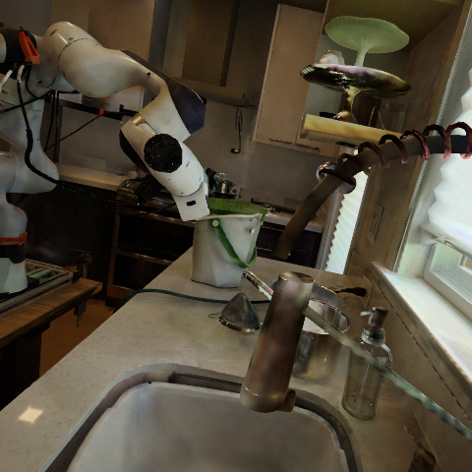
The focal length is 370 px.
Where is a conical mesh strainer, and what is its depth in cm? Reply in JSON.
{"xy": [239, 313], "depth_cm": 85.5}
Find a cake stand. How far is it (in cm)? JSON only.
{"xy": [352, 86], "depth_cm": 100.0}
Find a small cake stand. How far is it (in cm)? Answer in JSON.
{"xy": [380, 39], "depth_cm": 97.6}
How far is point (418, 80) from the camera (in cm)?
113.6
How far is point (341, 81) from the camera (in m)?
0.997
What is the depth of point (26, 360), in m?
1.103
